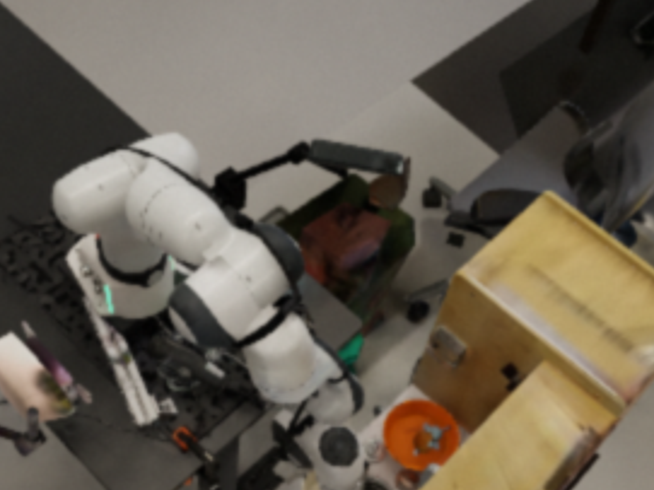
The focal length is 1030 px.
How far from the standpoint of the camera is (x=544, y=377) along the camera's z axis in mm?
1817

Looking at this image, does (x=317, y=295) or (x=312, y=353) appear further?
(x=317, y=295)

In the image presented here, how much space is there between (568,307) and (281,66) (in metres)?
1.891

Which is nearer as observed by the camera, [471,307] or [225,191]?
[471,307]

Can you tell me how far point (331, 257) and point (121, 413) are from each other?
0.772 meters

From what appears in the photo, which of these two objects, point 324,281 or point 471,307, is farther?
point 324,281

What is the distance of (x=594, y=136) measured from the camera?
2.528 metres

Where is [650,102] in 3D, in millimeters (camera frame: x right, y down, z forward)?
(813, -357, 2601)

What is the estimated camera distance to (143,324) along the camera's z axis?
2.041 m

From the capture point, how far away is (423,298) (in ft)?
9.705

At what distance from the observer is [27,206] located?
85.96 inches

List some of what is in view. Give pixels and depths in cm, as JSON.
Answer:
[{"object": "orange round container", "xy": [396, 445], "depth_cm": 214.9}, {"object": "chair", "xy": [486, 203], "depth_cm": 226.1}]

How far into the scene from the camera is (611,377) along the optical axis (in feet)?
5.936

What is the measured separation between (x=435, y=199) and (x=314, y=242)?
779 mm

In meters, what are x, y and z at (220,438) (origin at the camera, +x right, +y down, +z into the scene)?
(-0.199, 0.363, 1.931)

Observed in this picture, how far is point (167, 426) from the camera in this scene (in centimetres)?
192.2

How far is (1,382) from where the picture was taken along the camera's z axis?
1.845 metres

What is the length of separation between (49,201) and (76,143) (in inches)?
6.48
